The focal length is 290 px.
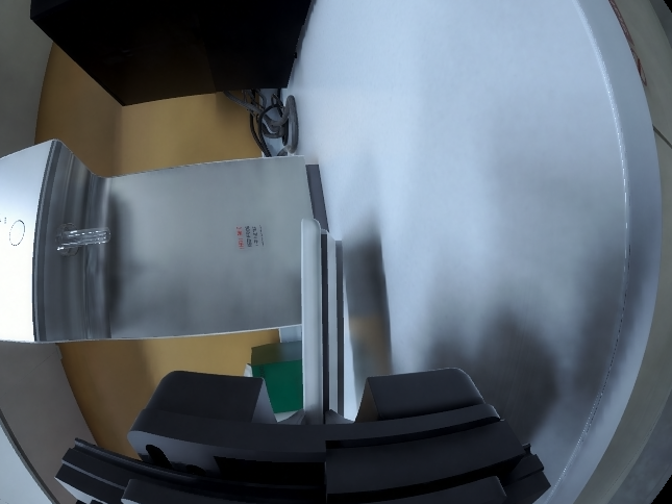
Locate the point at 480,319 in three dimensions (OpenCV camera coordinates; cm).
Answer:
(5.1, 2.4, 9.3)

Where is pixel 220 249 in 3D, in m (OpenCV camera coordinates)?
(-0.109, -0.002, 0.261)

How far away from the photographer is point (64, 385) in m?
0.483

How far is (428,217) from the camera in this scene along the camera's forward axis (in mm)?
121

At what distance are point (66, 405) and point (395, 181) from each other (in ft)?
3.072

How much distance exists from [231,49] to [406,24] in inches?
12.34

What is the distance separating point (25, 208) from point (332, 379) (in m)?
0.273

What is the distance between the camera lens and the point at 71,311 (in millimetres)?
176

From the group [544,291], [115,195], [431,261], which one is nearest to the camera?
[544,291]

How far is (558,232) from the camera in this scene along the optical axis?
2.34 inches

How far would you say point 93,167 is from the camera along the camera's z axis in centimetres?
49.5

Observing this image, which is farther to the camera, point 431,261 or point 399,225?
point 399,225

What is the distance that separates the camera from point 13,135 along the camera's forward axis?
1.090 feet

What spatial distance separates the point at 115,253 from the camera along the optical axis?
0.233 metres

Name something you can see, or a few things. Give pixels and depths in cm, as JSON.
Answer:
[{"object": "grey power cable", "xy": [292, 101], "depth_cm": 40.6}, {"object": "water dispenser", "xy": [206, 271], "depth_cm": 25.4}]

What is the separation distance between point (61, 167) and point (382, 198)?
0.273 metres

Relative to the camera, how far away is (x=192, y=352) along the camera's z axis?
60.6 centimetres

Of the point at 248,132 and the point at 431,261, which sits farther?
the point at 248,132
